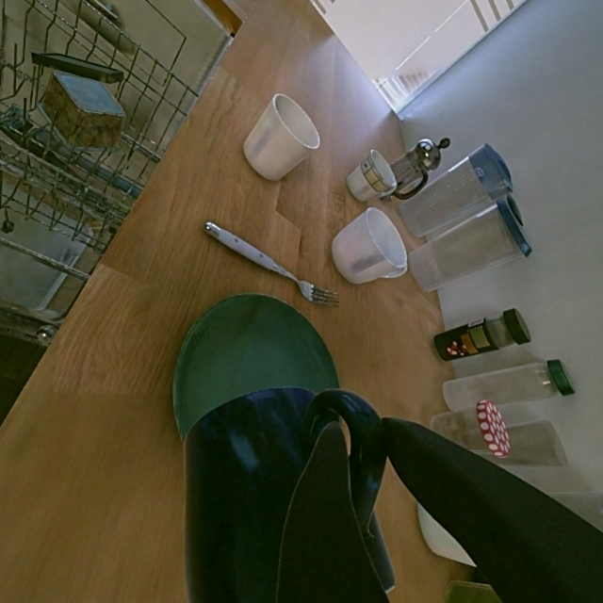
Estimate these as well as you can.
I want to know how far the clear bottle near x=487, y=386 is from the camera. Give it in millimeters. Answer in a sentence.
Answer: Relative to the camera, the clear bottle near x=487, y=386 sits at a depth of 532 mm.
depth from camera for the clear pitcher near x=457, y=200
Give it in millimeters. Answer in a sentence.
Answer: Looking through the camera, the clear pitcher near x=457, y=200 is about 726 mm away.
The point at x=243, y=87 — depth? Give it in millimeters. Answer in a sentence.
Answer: Relative to the camera, the point at x=243, y=87 sits at a depth of 509 mm.
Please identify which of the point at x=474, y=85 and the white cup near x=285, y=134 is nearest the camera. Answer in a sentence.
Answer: Of the point at x=474, y=85 and the white cup near x=285, y=134, the one in front from the camera's view is the white cup near x=285, y=134.
